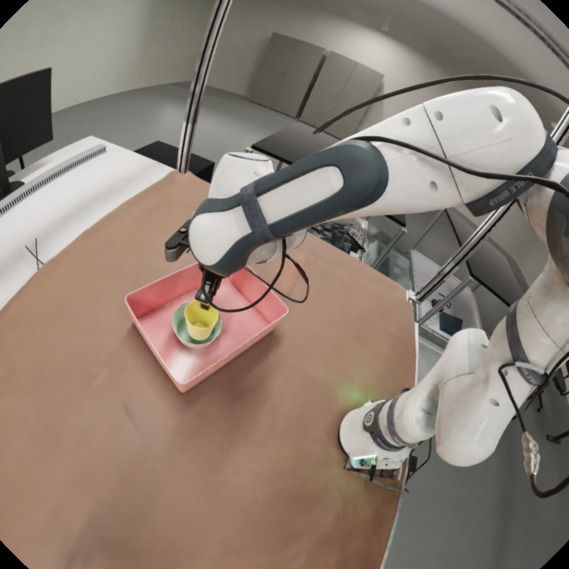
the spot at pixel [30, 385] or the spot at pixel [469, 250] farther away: spot at pixel [469, 250]
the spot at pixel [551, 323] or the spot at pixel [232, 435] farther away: spot at pixel [232, 435]
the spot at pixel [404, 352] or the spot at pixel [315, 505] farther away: spot at pixel [404, 352]
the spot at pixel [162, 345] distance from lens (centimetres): 57.3
